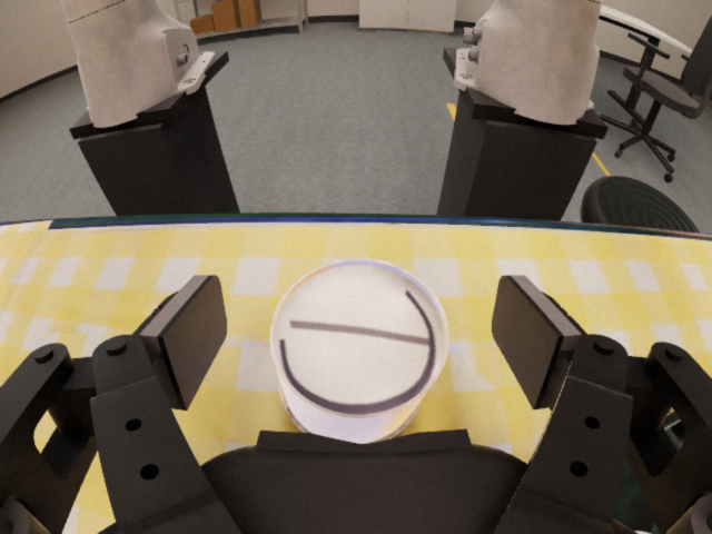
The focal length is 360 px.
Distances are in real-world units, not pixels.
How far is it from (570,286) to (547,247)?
0.033 m

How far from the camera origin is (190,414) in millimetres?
156

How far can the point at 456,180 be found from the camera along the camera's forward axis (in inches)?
18.73

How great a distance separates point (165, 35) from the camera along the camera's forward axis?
0.312m

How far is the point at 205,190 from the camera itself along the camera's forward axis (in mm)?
487

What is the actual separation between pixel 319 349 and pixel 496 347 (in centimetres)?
11.4

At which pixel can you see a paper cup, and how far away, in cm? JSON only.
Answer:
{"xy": [382, 355], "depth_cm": 10.4}

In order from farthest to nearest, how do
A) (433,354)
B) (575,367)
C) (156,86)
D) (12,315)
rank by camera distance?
(156,86) → (12,315) → (433,354) → (575,367)

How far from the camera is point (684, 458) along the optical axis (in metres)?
0.040

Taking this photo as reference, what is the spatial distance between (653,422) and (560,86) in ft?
1.158

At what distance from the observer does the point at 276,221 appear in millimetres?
237

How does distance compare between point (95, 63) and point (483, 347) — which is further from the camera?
point (95, 63)

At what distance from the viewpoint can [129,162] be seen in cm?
38.3

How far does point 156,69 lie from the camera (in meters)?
0.328

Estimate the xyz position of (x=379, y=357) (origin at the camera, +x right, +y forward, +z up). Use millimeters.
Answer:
(7, 104, -27)

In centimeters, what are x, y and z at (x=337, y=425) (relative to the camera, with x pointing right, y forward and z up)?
(-0.6, 10.3, -4.9)

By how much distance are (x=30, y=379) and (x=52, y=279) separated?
0.229m

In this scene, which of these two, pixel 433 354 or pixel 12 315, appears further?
pixel 12 315
